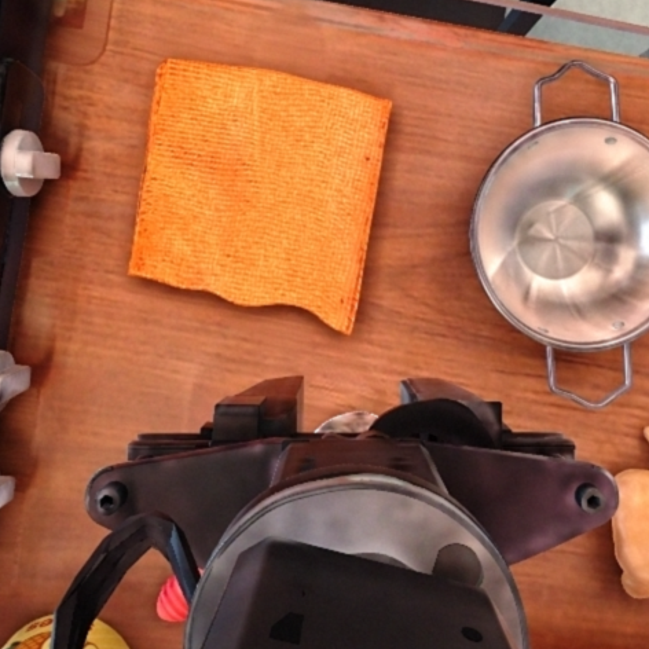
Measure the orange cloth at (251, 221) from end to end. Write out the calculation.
Real size ≈ 10.5 cm
Opposite edges: (237, 304), (277, 71)
Size in the image = √((277 - 237)² + (304 - 71)²) = 236 px
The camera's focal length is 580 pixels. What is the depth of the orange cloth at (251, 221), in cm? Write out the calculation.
Depth = focal length · real size / size in the image = 580 · 10.5 / 236 = 25.8 cm
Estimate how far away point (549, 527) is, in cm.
11.0
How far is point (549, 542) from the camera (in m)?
0.110
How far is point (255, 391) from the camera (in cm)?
15.1
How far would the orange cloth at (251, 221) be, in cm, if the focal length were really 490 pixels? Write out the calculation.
Depth = focal length · real size / size in the image = 490 · 10.5 / 236 = 21.8 cm
